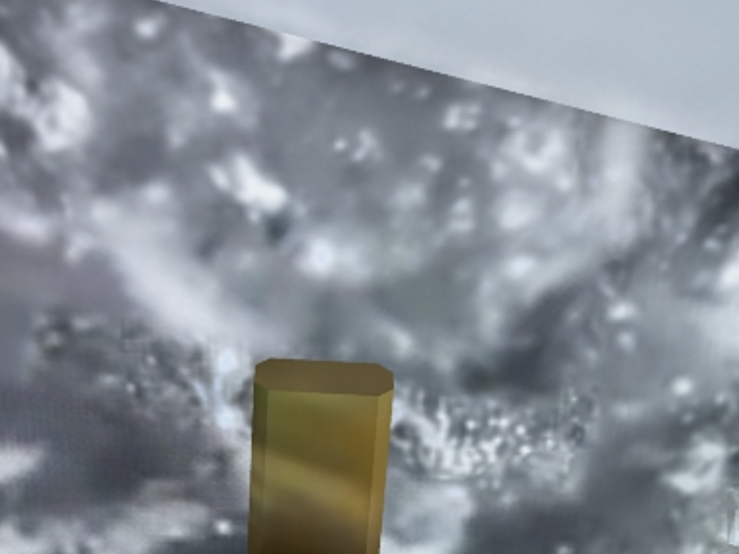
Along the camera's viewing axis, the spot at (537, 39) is 12 centimeters out.
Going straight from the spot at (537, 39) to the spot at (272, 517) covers 4 centimeters.
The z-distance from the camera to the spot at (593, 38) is 12 centimeters.
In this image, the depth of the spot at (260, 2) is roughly 12 centimeters.
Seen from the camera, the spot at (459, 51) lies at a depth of 12 centimeters.
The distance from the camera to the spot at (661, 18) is 12 centimeters.
